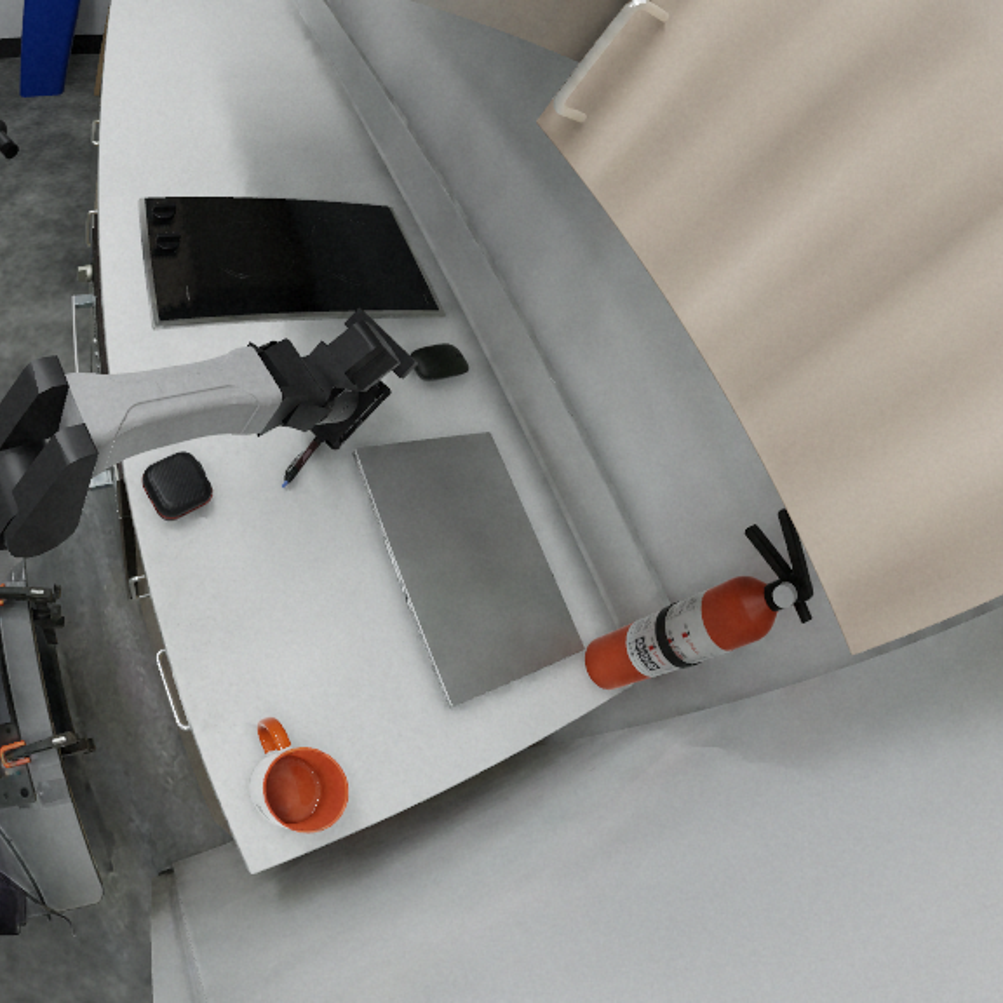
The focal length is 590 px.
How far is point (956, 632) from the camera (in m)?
0.447
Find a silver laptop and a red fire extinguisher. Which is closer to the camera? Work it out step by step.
Silver laptop: pixel (504, 577), depth: about 79.9 cm
Red fire extinguisher: pixel (720, 612), depth: about 63.3 cm
Comparison: 63.3 < 79.9
Closer to the camera: red fire extinguisher
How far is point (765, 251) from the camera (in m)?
0.296
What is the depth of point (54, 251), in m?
1.574
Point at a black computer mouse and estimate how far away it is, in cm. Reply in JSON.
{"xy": [444, 361], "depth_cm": 91.4}
